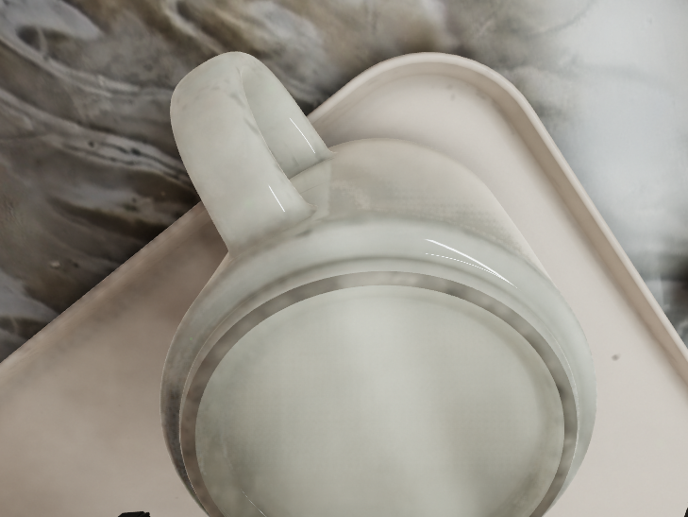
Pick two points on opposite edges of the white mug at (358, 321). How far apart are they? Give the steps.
True size ≈ 6.9 cm
Endpoints: (184, 315), (583, 330)
Apparent size = √((583 - 184)² + (330 - 315)²) = 399 px
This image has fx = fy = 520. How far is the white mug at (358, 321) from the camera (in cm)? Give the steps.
Depth = focal length × true size / apparent size = 520 × 6.9 / 399 = 9.0 cm
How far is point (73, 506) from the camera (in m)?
0.197
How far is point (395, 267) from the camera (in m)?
0.082
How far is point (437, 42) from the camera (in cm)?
15.1
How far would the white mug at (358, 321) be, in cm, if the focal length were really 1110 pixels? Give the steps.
Depth = focal length × true size / apparent size = 1110 × 6.9 / 399 = 19.2 cm
